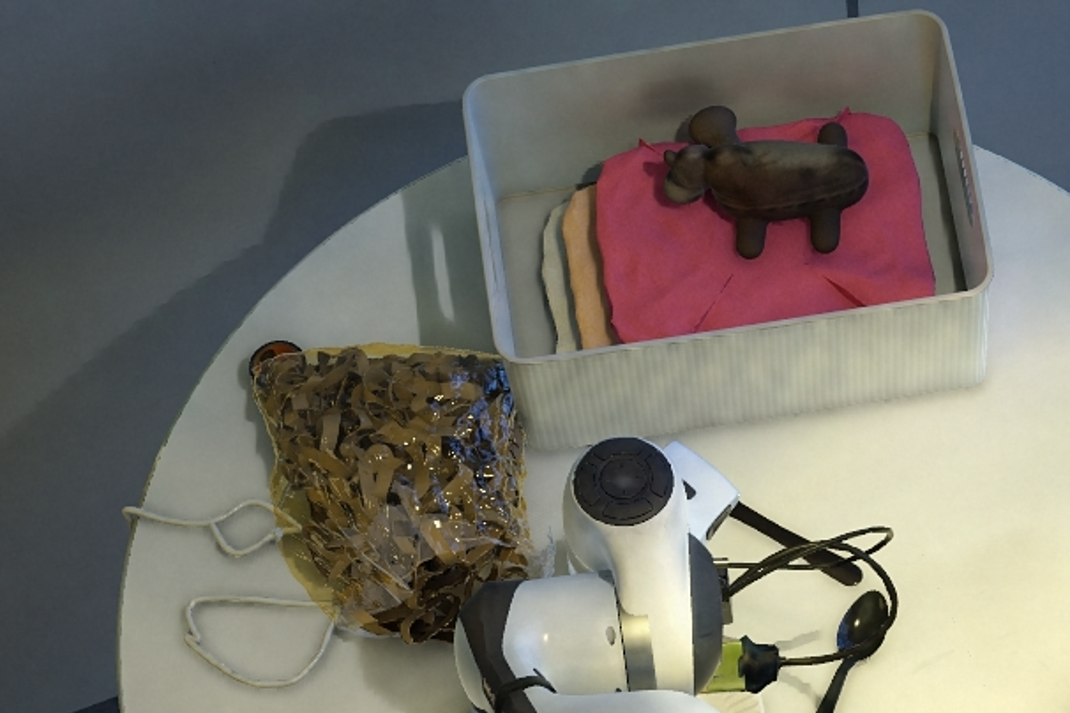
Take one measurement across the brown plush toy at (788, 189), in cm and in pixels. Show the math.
Physical span ≈ 15.0 cm
Endpoints: (667, 172), (859, 200)
Apparent span = √((859 − 667)² + (200 − 172)²) = 194 px
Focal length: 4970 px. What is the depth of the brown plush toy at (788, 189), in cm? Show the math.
Distance = focal length × physical span / apparent span = 4970 × 15.0 / 194 = 384.3 cm
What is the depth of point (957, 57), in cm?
461.7
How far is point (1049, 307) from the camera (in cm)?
391.1
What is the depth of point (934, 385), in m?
3.868
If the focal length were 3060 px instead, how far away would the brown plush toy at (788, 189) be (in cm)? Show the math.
Distance = focal length × physical span / apparent span = 3060 × 15.0 / 194 = 236.6 cm
